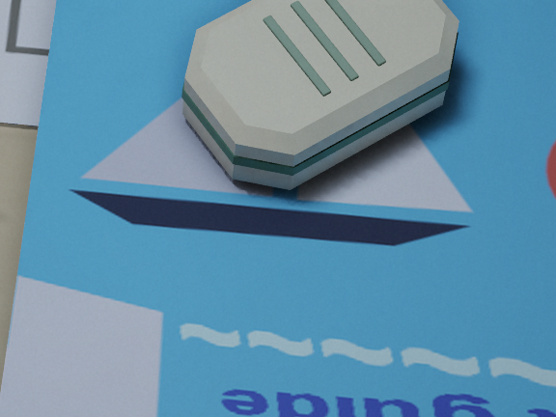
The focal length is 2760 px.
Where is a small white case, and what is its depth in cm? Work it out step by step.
Location: (285, 57)
Opposite edges: (181, 95), (444, 95)
Apparent size = 444 - 181 = 263 px
True size ≈ 6.4 cm
Depth = focal length × true size / apparent size = 2760 × 6.4 / 263 = 67.2 cm
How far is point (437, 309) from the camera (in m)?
0.652
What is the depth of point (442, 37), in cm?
66.4
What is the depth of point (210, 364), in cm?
64.3
